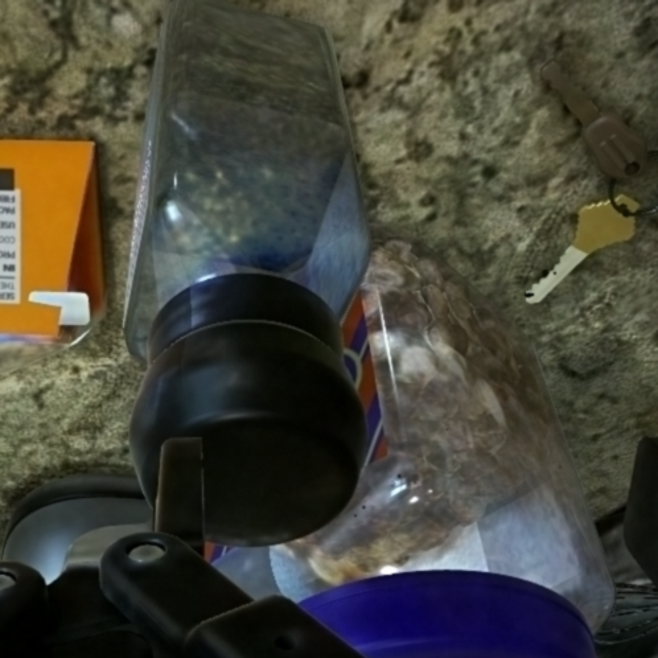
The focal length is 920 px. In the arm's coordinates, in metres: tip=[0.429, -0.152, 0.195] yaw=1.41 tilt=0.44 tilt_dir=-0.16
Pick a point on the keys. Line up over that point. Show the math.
Keys: pixel (597, 219)
Going straight down, the gripper lands at: (327, 22)
Offset right in the picture ≈ 0.109 m
Offset up in the picture ≈ -0.074 m
Picture right, in the arm's axes = (cos(yaw), sin(yaw)) = (cos(1.41), sin(1.41)) = (0.160, 0.987)
Picture up, in the arm's axes = (-sin(yaw), cos(yaw)) = (-0.987, 0.160)
Move = offset right * picture right + offset up * picture up = 0.109 * (0.160, 0.987) + (-0.074) * (-0.987, 0.160) = (0.090, 0.096) m
New position = tip + move = (0.429, -0.152) + (0.090, 0.096) = (0.519, -0.056) m
Distance to move = sqrt(0.090^2 + 0.096^2) = 0.132 m
Lined up already (within 0.02 m)? 0.132 >= 0.02, so no
